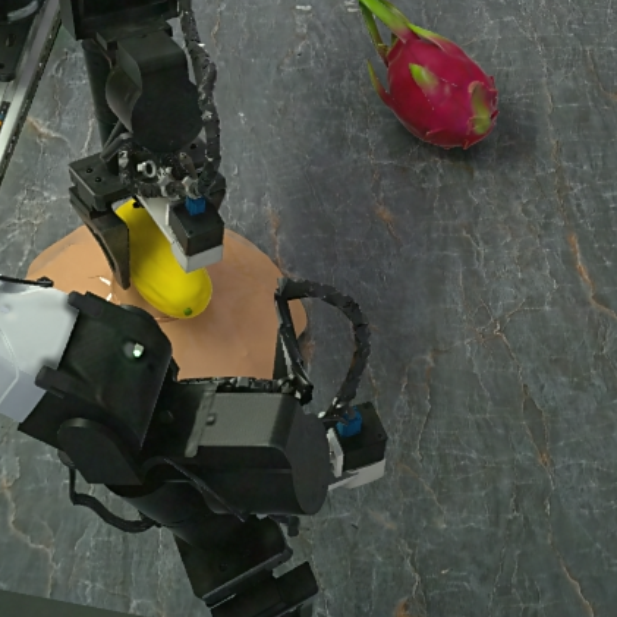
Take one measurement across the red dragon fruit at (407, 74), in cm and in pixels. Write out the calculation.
Real span ≈ 8.1 cm
Opposite edges: (384, 102), (442, 36)
Apparent span = √((442 − 384)² + (102 − 36)²) = 88 px
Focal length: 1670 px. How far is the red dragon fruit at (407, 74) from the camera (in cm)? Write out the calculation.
Distance from the camera = focal length × real span / apparent span = 1670 × 8.1 / 88 = 153.7 cm
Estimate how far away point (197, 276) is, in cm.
128.5
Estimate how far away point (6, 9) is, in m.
1.593
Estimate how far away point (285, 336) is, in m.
0.963
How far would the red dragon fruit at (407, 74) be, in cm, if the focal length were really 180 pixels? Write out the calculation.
Distance from the camera = focal length × real span / apparent span = 180 × 8.1 / 88 = 16.6 cm
